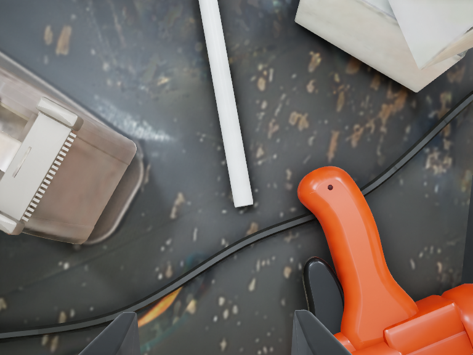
Prompt: What's the forward offset of the white glue stick from the fingertips along the tool axis?
Response: 0.207 m

Prompt: The black cord seen at 246,241 — depth?
Response: 0.298 m

Prompt: What lateral offset do the fingertips have to make up to be aligned with the black cord seen at 246,241?
Response: right 0.013 m

Prompt: What is the distance between the camera and pixel 404,66?
Response: 0.288 m

Prompt: Does the hand's line of travel pass pixel 247,226 at a distance of 0.04 m or less?
Response: no

